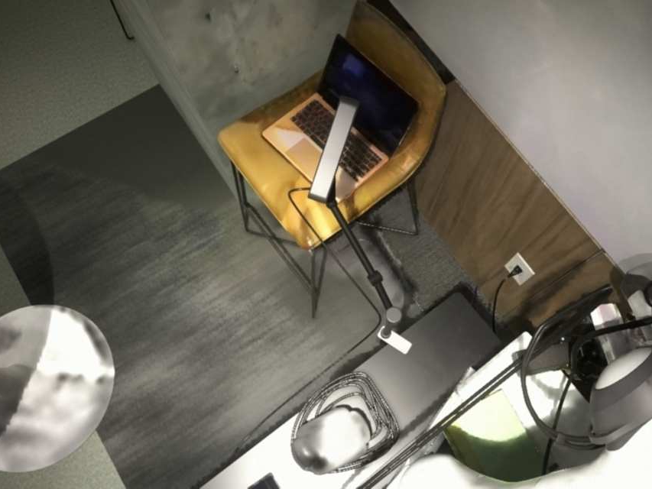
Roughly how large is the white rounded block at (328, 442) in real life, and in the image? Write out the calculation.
Real span ≈ 15.3 cm
Edge pixels: (295, 459), (366, 423)
Span in pixels = sqrt((366 - 295)^2 + (459 - 423)^2) = 80 px
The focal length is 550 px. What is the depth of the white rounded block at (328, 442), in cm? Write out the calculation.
Distance from the camera = focal length * real span / span in pixels = 550 * 15.3 / 80 = 105.2 cm
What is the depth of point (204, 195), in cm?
231.6
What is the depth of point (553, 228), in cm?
145.6
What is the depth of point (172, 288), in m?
2.19
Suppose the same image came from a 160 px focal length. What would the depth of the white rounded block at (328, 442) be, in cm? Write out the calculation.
Distance from the camera = focal length * real span / span in pixels = 160 * 15.3 / 80 = 30.6 cm
